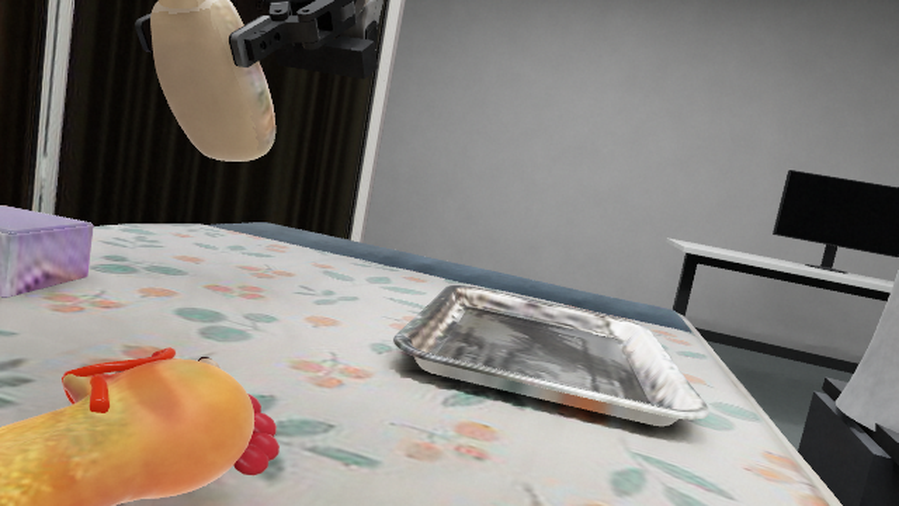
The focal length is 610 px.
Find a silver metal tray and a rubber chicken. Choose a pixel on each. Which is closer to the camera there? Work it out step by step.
Silver metal tray: pixel (587, 354), depth: about 47.5 cm
Rubber chicken: pixel (180, 432), depth: about 15.1 cm
Compare the depths: 15.1 < 47.5
Closer to the camera: rubber chicken
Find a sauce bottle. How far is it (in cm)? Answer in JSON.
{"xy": [190, 85], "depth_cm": 41.1}
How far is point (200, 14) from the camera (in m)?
0.379
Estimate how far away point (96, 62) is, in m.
0.914
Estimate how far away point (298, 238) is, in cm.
82.8
